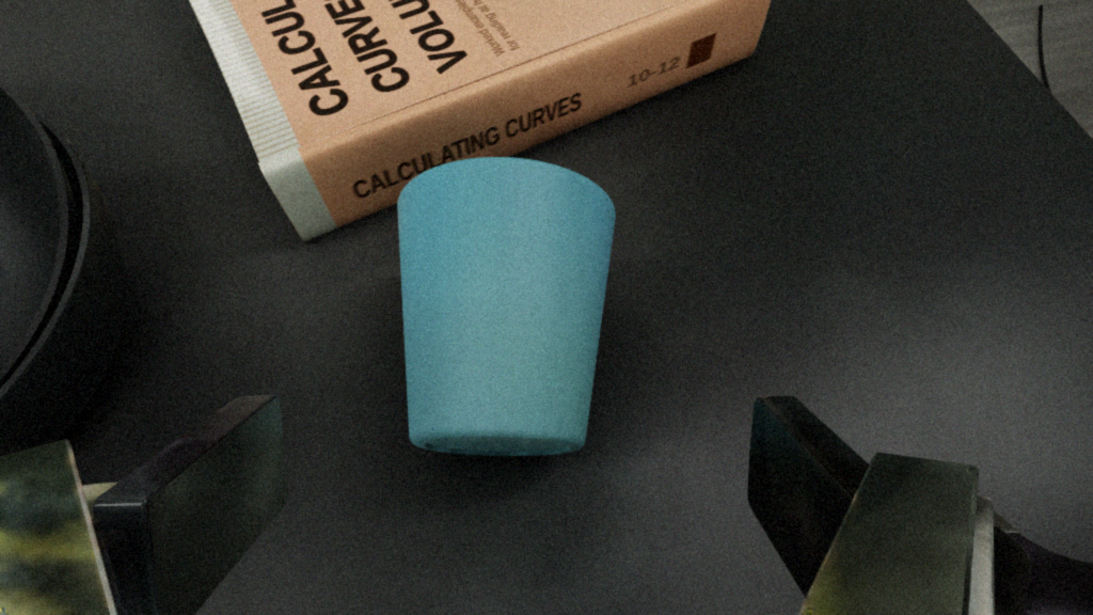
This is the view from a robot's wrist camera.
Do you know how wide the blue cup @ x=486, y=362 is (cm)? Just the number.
6.4
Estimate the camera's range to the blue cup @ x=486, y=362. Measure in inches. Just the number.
6.7
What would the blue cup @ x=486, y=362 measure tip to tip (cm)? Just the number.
9.6
